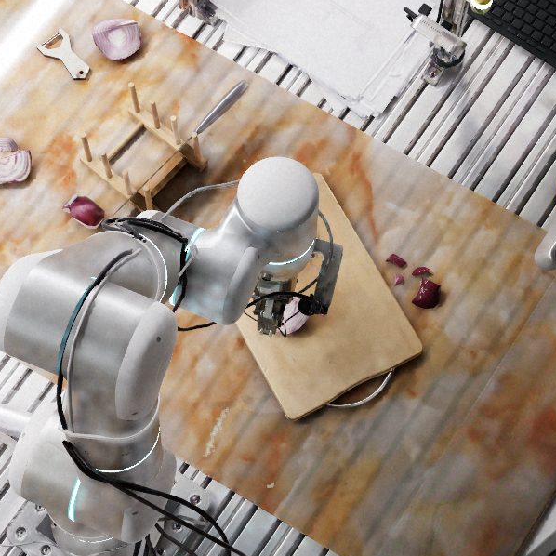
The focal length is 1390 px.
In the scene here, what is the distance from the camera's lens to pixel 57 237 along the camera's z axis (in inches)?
85.73

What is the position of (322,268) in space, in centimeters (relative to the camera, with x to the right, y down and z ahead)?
(5.7, -1.3, 178.4)

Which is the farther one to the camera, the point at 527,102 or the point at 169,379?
the point at 527,102

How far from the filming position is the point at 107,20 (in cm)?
228.8

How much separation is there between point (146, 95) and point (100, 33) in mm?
124

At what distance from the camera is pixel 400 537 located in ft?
6.632

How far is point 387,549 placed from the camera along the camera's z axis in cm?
201.6

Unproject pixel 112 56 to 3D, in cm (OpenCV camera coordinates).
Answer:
(-27.0, -36.1, 226.6)

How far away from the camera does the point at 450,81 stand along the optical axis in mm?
2269

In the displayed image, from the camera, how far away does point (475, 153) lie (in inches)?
87.64

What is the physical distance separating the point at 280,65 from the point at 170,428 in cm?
62.8

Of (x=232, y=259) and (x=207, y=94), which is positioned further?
(x=207, y=94)

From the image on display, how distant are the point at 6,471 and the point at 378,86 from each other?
2.769ft

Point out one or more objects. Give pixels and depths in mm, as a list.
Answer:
- wooden rack (139, 111): 2227 mm
- silver kitchen knife (231, 94): 2150 mm
- metal peeler (73, 70): 2266 mm
- white paper sheets (265, 42): 2278 mm

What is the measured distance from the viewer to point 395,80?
2.259 metres

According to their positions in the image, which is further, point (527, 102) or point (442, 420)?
point (527, 102)

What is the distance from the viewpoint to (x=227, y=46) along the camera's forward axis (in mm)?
2291

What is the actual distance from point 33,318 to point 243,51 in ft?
3.676
